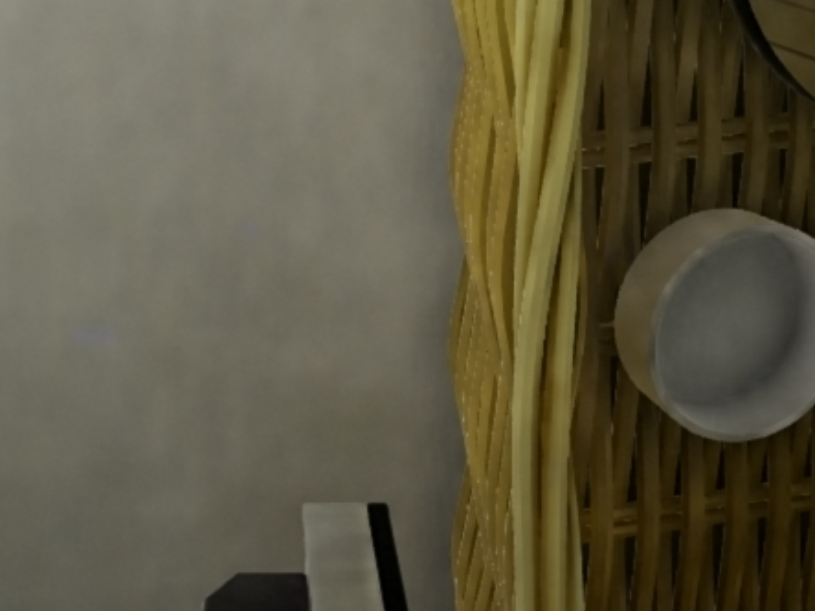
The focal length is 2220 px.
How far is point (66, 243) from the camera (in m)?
0.283
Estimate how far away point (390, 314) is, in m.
0.297
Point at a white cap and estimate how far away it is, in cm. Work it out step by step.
Position in the image: (766, 314)
Endpoints: (662, 409), (804, 233)
Size in the image = √((804 − 662)² + (409 − 233)²) = 226 px
Physical size ≈ 3.0 cm
Depth = focal length × physical size ÷ size in the image = 2220 × 3.0 ÷ 226 = 29.5 cm
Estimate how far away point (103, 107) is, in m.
0.281
